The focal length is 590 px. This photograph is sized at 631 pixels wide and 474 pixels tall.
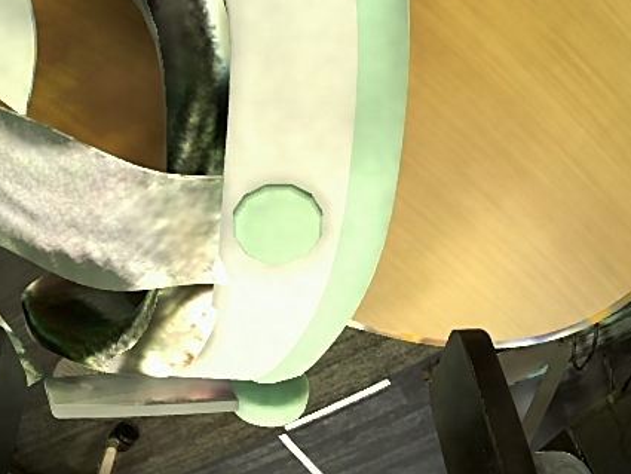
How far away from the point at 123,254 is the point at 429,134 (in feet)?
0.51

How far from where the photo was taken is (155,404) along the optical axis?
0.22 meters

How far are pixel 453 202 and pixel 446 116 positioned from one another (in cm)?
4.0

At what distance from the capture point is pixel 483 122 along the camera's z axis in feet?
0.83

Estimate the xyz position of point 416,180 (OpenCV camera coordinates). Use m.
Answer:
(0.046, -0.025, 0.264)

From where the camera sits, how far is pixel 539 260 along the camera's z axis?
0.27 meters

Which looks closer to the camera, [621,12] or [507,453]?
[507,453]

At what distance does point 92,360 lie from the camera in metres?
0.20

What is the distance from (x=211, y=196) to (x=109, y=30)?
0.361ft

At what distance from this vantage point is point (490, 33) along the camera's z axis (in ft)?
0.78

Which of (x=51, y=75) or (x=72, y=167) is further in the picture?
(x=51, y=75)

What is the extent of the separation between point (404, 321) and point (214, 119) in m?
0.17

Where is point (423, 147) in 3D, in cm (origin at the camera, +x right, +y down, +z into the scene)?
(4.9, -3.9, 25.8)

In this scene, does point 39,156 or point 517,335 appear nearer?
point 39,156

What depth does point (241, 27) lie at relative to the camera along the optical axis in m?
0.14

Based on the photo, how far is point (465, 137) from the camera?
256 mm

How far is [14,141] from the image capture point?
0.13 m
